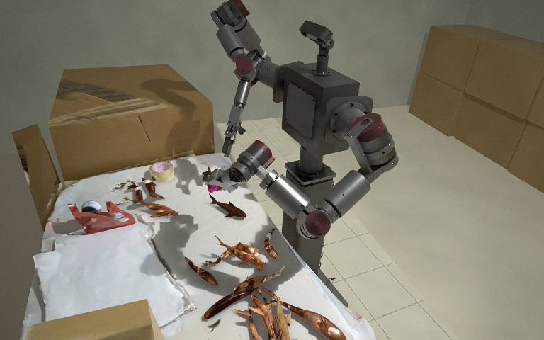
Looking at this photo, what's the depth of the spot at pixel (261,295)?
(a) 1.18 meters
(b) 2.24 meters

(a) 1.18 meters

how far apart the clear packing tape roll @ (159,171) and the cardboard carton @ (161,128)
(a) 0.20 meters
(b) 0.41 meters

(a) 0.20 meters

Depth reading at the cardboard carton @ (161,128)?
(a) 3.21 meters
(b) 1.77 meters
(c) 0.98 meters

(b) 1.77 meters

What is the Euclidean distance between the spot at pixel (290,122) and the red tape dispenser @ (88,214)?
(a) 1.19 meters
(b) 0.84 meters
(c) 0.59 meters
(d) 1.70 meters

(b) 0.84 meters

For the spot at pixel (133,134) and the red tape dispenser @ (88,214), how much farther from the camera is the first?
(a) 0.17 meters
(b) 0.59 meters
(c) 0.39 meters
(d) 0.26 meters

(c) 0.39 meters

The spot at pixel (290,122) — depth?
(a) 0.22 meters
(b) 0.43 meters
(c) 0.81 meters
(d) 1.55 meters

(d) 1.55 meters

